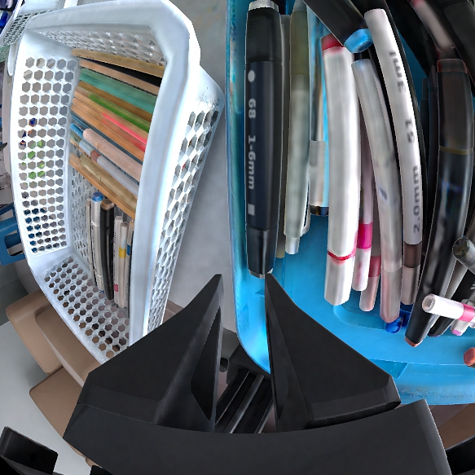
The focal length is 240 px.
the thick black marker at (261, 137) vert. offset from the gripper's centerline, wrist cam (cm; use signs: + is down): -6.1
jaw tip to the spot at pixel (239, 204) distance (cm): 4.8
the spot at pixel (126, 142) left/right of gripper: left
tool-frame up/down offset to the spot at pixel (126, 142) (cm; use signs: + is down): -5.1
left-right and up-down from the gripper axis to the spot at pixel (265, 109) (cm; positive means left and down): [-1.0, -7.4]
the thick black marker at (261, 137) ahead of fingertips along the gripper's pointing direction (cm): 3.1
